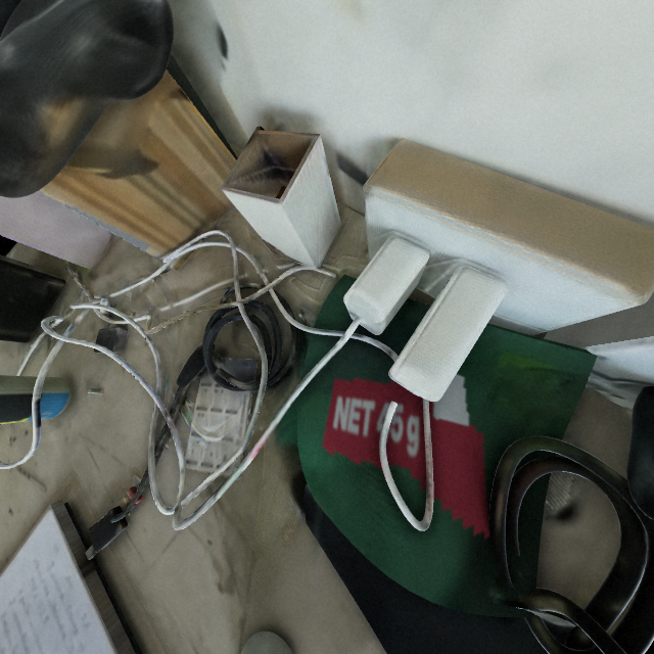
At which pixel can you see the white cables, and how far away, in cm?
(241, 468), 11.4 cm

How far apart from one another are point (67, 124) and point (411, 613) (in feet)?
1.03

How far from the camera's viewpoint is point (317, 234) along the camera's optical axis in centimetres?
16.6

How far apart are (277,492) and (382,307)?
0.510 feet

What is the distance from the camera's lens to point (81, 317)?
0.19 meters

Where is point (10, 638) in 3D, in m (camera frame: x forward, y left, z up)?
(0.166, 0.251, -0.247)

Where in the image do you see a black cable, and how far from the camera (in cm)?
(216, 321), 18.0 cm

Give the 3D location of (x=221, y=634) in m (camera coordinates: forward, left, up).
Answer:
(0.143, 0.072, -0.209)

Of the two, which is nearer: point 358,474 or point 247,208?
point 358,474

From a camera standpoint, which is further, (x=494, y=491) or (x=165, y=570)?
(x=165, y=570)

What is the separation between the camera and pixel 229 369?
18.7cm

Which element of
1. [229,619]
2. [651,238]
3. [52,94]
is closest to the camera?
[651,238]

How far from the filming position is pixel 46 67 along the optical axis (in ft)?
0.30

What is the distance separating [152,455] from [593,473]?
0.929 feet

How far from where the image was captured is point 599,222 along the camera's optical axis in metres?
0.08

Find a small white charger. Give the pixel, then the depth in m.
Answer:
(384, 277), 0.113 m

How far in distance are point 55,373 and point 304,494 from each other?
1.036 ft

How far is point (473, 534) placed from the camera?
105mm

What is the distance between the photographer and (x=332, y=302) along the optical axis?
0.568ft

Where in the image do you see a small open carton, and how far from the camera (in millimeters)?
(280,208), 124 millimeters

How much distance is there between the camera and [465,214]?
0.307 feet
